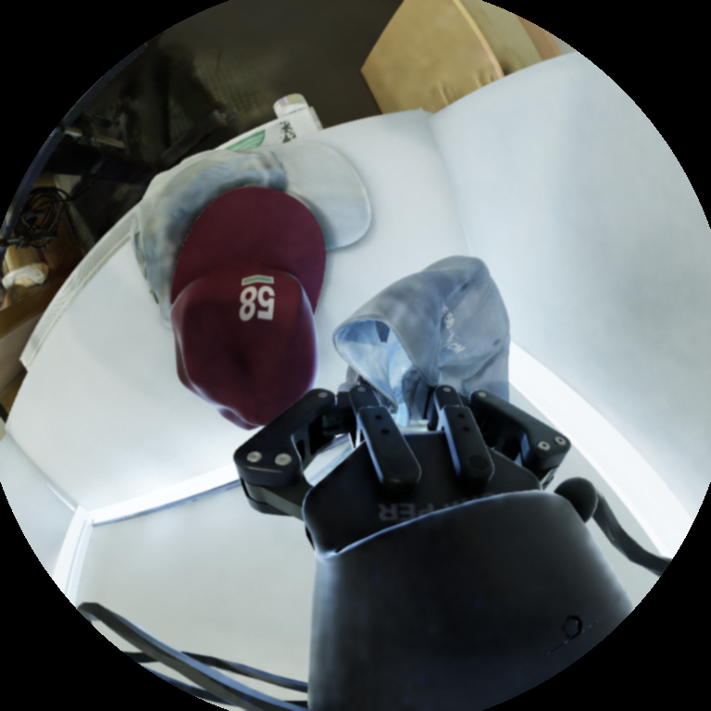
To bring the jaws onto the grey cap at (182, 190) vertically in the wrist view, the gripper should travel 15.7 centimetres up.
The dark red cap at (249, 325) is located 13.9 centimetres from the end effector's fingertips.
With respect to the gripper tips, the lateral displacement of the grey cap at (182, 190) is 18.3 centimetres to the left.
